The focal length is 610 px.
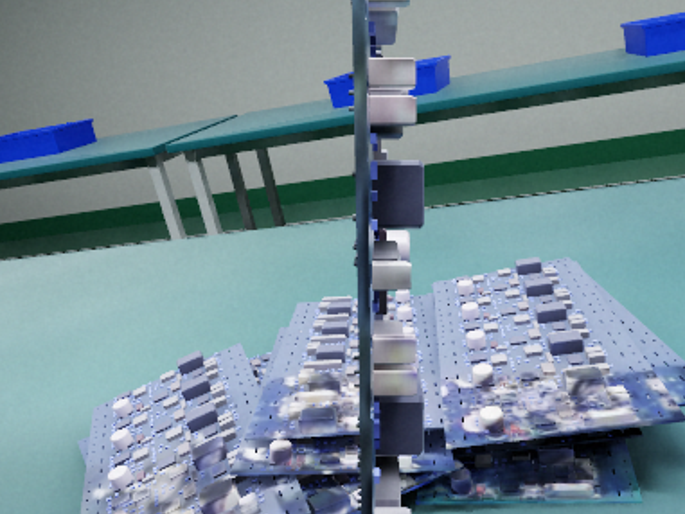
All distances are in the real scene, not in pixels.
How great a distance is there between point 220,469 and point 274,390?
5.0 centimetres

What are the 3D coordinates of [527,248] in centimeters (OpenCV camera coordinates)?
(17.9, -0.7, 57.1)

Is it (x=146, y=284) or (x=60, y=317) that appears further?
(x=146, y=284)

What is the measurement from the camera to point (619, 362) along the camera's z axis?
29.6 cm

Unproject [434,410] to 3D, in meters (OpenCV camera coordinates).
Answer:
(0.046, 0.076, 0.297)

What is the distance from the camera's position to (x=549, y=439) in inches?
11.68

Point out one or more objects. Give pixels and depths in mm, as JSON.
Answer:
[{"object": "blue circuit board", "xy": [380, 212], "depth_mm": 93}]

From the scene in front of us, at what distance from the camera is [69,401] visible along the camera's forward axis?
47.2cm

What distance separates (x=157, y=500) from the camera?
29.8 cm

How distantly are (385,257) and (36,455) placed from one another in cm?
40.4

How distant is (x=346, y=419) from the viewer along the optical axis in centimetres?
29.1

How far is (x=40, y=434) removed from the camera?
435mm

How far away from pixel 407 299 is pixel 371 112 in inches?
14.76

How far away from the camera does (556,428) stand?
0.260 meters

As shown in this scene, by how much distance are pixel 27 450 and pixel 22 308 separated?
341 mm

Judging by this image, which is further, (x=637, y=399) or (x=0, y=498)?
(x=0, y=498)

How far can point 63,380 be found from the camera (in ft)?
1.674

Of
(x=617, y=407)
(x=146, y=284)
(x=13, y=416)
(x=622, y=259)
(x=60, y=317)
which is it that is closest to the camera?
(x=617, y=407)
